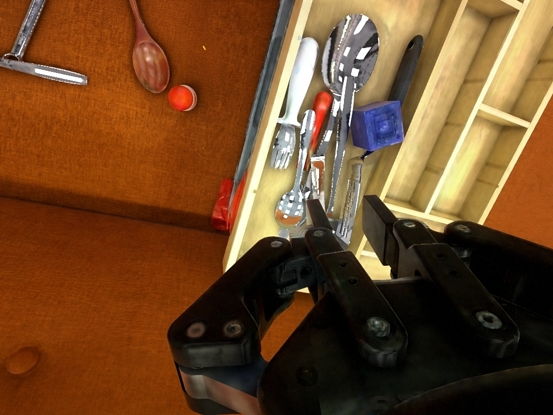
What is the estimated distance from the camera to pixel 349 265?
9.6 cm

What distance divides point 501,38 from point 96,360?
510 millimetres

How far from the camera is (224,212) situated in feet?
1.558

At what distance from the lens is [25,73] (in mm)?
374

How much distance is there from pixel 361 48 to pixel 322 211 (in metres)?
0.247

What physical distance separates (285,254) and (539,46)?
1.444 ft

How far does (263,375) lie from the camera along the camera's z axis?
0.233 ft

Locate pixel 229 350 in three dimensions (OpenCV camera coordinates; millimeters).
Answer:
(-12, 36, 77)

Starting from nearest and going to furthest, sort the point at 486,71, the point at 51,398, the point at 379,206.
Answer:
1. the point at 379,206
2. the point at 51,398
3. the point at 486,71

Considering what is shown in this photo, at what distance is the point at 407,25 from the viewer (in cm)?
32.6

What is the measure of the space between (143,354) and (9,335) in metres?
0.115

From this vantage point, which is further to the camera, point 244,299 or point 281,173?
point 281,173

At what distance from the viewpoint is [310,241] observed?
0.120 m

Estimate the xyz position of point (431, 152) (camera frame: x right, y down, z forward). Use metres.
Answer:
(0.192, -0.069, 0.382)

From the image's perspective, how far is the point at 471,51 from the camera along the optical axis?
347 mm

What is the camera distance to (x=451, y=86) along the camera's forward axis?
35.7 cm

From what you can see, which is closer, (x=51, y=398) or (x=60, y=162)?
(x=51, y=398)
